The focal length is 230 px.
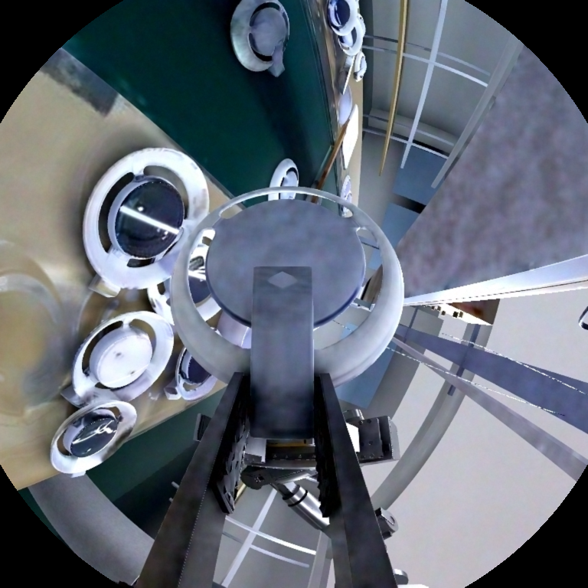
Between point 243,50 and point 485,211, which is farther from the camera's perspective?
point 485,211

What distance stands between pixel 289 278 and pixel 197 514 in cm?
8.7

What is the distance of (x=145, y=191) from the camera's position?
15.8 cm

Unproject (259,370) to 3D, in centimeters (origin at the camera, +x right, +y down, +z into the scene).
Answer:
(-1.4, 3.1, 8.9)

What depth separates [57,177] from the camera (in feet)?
0.30

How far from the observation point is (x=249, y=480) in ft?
1.46

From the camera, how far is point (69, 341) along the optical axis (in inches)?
5.70

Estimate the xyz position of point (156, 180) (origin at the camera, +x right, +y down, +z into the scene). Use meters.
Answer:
(-0.120, -0.099, 0.163)

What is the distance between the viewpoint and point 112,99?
0.10 meters

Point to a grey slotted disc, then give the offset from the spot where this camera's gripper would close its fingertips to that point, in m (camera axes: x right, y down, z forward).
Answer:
[268, 40], offset (-0.028, -0.377, 0.081)

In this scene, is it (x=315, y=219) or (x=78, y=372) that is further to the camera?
(x=78, y=372)

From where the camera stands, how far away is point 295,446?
0.672 feet

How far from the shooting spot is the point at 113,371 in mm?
183

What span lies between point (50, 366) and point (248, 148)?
387 mm

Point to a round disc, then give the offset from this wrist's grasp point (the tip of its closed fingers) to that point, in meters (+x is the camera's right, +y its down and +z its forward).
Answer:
(343, 34), offset (0.122, -0.657, 0.201)

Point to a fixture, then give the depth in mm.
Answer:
[135,210], 157 mm

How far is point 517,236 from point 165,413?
0.59 m

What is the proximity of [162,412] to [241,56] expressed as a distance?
0.56 m

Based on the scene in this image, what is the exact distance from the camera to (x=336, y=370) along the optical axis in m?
0.10
